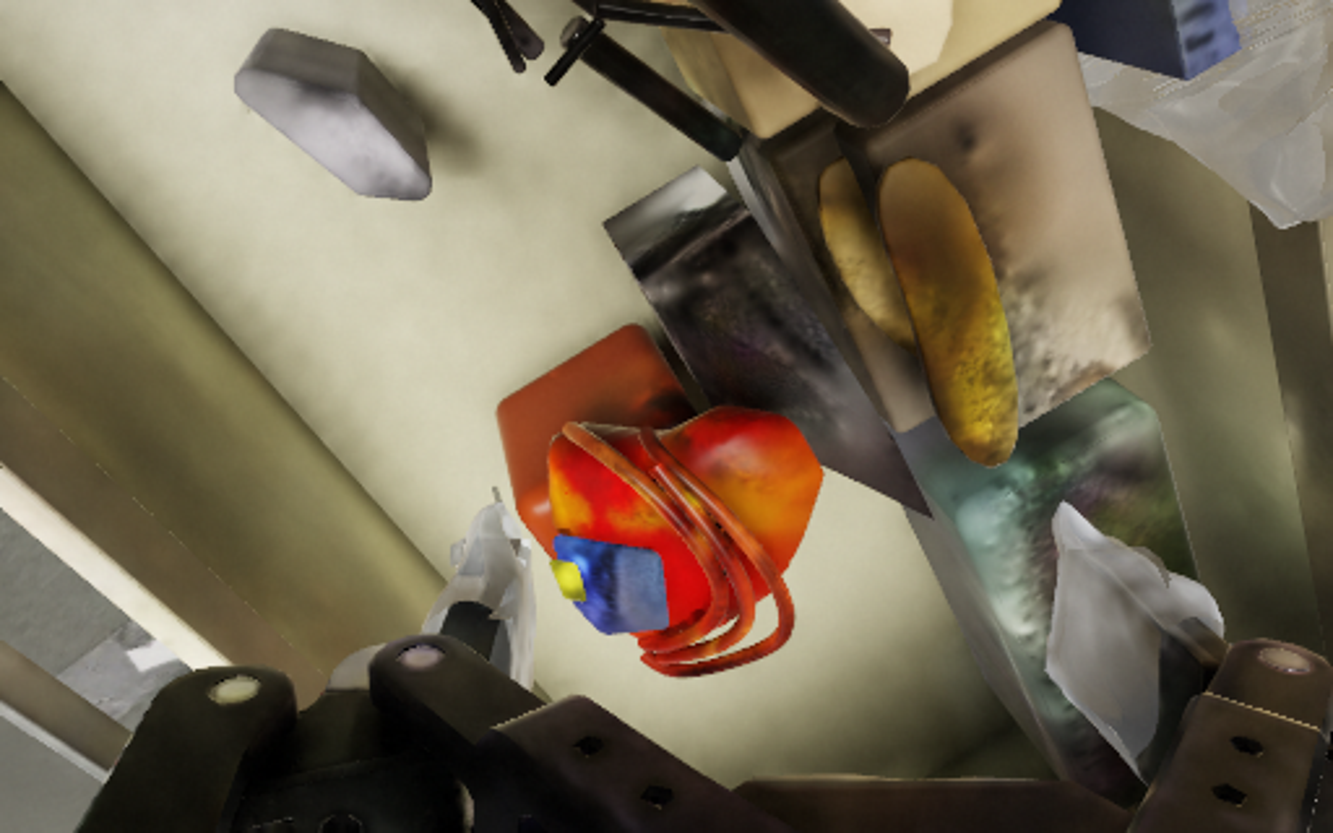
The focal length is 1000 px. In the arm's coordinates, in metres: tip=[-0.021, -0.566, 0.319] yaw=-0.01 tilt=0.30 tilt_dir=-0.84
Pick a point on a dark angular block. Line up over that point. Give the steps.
Dark angular block: pixel (675, 248)
Spot straight below the gripper: (556, 179)
Gap right in the image: about 0.032 m
Gap up in the image: about -0.010 m
Image right, in the arm's axes = (cos(yaw), sin(yaw)) = (cos(-0.01), sin(-0.01)) = (1.000, -0.010)
Image up, in the arm's axes = (-sin(yaw), cos(yaw)) = (0.010, 1.000)
Move = gap right * image right + gap up * image up = 0.032 * (1.000, -0.010) + (-0.010) * (0.010, 1.000) = (0.032, -0.010) m
Goal = tip + move = (-0.021, -0.566) + (0.032, -0.010) = (0.011, -0.576) m
Length of the move = sqrt(0.032^2 + (-0.010)^2) = 0.034 m
Lined up already (within 0.02 m)? 0.034 >= 0.02, so no
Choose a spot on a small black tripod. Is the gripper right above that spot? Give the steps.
Small black tripod: pixel (865, 55)
Spot straight below the gripper: (556, 179)
Gap right in the image: about 0.034 m
Gap up in the image: about 0.072 m
Image right, in the arm's axes = (cos(yaw), sin(yaw)) = (cos(-0.01), sin(-0.01)) = (1.000, -0.010)
Image up, in the arm's axes = (-sin(yaw), cos(yaw)) = (0.010, 1.000)
Move = gap right * image right + gap up * image up = 0.034 * (1.000, -0.010) + 0.072 * (0.010, 1.000) = (0.035, 0.072) m
Goal = tip + move = (-0.021, -0.566) + (0.035, 0.072) = (0.014, -0.494) m
Length of the move = sqrt(0.035^2 + 0.072^2) = 0.080 m
Lined up (within 0.02 m)? 0.080 >= 0.02, so no
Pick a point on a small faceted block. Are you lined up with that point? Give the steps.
Small faceted block: pixel (357, 123)
Spot straight below the gripper: (556, 179)
Gap right in the image: about -0.067 m
Gap up in the image: about 0.040 m
Image right, in the arm's axes = (cos(yaw), sin(yaw)) = (cos(-0.01), sin(-0.01)) = (1.000, -0.010)
Image up, in the arm's axes = (-sin(yaw), cos(yaw)) = (0.010, 1.000)
Move = gap right * image right + gap up * image up = -0.067 * (1.000, -0.010) + 0.040 * (0.010, 1.000) = (-0.067, 0.041) m
Goal = tip + move = (-0.021, -0.566) + (-0.067, 0.041) = (-0.088, -0.525) m
Length of the move = sqrt((-0.067)^2 + 0.041^2) = 0.079 m
Lined up (within 0.02 m)? 0.079 >= 0.02, so no
